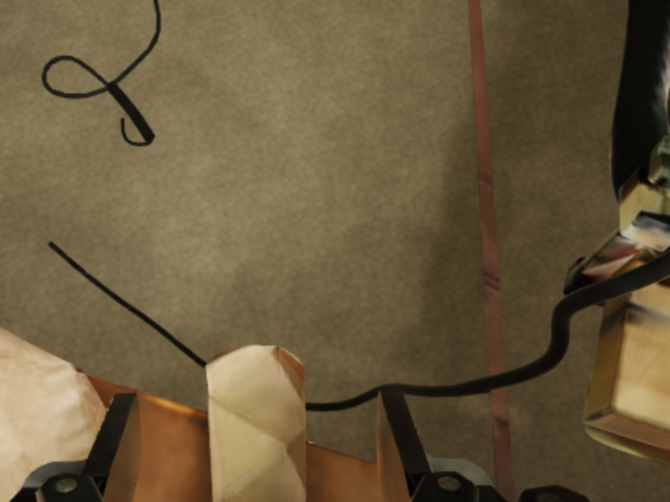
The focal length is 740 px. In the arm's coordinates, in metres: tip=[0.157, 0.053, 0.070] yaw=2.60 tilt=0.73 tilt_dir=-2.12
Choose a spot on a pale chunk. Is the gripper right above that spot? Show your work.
Pale chunk: pixel (242, 467)
Where the gripper would land: (259, 448)
Offset right in the picture ≈ -0.007 m
Offset up in the picture ≈ -0.006 m
Picture right, in the arm's axes = (cos(yaw), sin(yaw)) = (cos(2.60), sin(2.60)) = (-0.857, 0.516)
Picture up, in the arm's axes = (-sin(yaw), cos(yaw)) = (-0.516, -0.857)
Move = offset right * picture right + offset up * picture up = -0.007 * (-0.857, 0.516) + (-0.006) * (-0.516, -0.857) = (0.009, 0.002) m
Goal = tip + move = (0.157, 0.053) + (0.009, 0.002) = (0.166, 0.055) m
Distance to move = sqrt(0.009^2 + 0.002^2) = 0.009 m
Lined up (within 0.02 m)? 0.009 < 0.02, so yes
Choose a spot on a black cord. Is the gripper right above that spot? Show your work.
Black cord: pixel (642, 275)
Where the gripper would land: (259, 448)
Offset right in the picture ≈ 0.151 m
Offset up in the picture ≈ 0.069 m
Picture right, in the arm's axes = (cos(yaw), sin(yaw)) = (cos(2.60), sin(2.60)) = (-0.857, 0.516)
Picture up, in the arm's axes = (-sin(yaw), cos(yaw)) = (-0.516, -0.857)
Move = offset right * picture right + offset up * picture up = 0.151 * (-0.857, 0.516) + 0.069 * (-0.516, -0.857) = (-0.165, 0.019) m
Goal = tip + move = (0.157, 0.053) + (-0.165, 0.019) = (-0.008, 0.072) m
Distance to move = sqrt((-0.165)^2 + 0.019^2) = 0.166 m
Lined up (within 0.02 m)? 0.166 >= 0.02, so no
